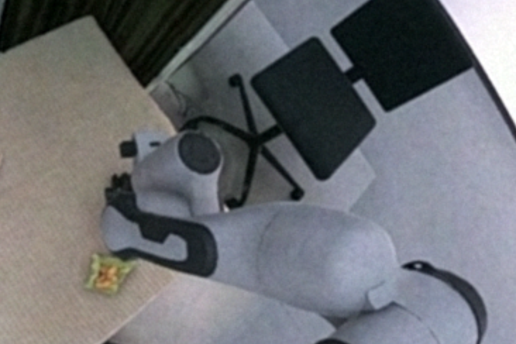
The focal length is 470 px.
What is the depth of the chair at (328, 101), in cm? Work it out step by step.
Real span ≈ 43.4 cm
Edges: (293, 48), (359, 146)
Span in the image = √((359 - 293)² + (146 - 48)²) = 118 px
Distance = focal length · real span / span in the image = 470 · 43.4 / 118 = 172.9 cm
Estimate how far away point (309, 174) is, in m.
2.12
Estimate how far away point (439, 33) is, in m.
1.43
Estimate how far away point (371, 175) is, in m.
2.32
